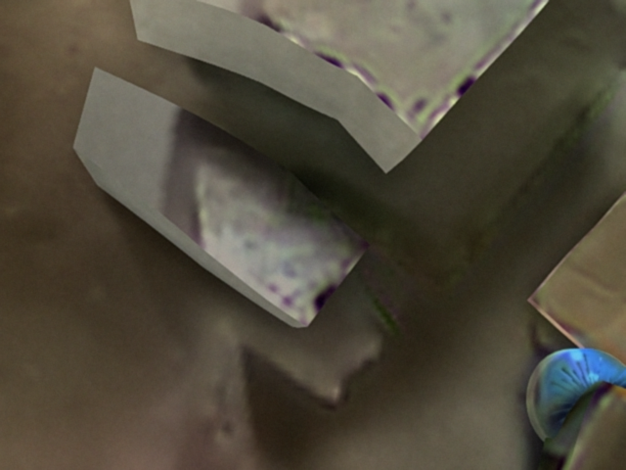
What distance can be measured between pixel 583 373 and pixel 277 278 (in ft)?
0.454

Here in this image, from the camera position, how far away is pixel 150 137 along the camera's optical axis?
225 millimetres

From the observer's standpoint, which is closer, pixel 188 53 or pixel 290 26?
pixel 290 26

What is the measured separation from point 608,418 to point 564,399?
17 mm

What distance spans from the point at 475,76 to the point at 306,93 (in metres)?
0.062

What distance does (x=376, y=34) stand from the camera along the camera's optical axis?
220 millimetres

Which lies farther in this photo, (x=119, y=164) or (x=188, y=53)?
(x=188, y=53)

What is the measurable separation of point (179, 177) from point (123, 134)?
2.4 centimetres

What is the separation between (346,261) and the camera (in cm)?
23.1

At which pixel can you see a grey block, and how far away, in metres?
(201, 208), 0.225 metres

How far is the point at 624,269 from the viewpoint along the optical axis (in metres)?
0.294

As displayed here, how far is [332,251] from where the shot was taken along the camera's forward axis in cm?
23.1

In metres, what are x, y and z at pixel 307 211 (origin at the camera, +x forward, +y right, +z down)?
(0.231, -0.002, -0.008)

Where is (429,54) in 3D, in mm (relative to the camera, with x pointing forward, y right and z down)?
(223, 39, -61)

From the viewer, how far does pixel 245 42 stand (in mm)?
233

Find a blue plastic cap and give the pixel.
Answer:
(546, 399)

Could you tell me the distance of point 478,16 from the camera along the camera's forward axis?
0.229 metres

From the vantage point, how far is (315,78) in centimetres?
23.1
